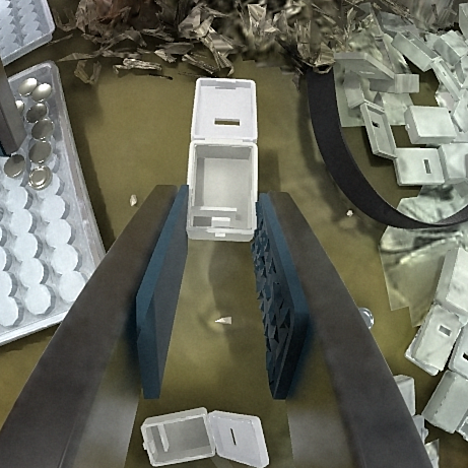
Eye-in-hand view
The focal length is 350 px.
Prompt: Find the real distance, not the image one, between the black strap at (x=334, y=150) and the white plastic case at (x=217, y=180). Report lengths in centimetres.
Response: around 6.5 cm

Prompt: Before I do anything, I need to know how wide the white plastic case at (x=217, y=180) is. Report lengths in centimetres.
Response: around 1.9 cm

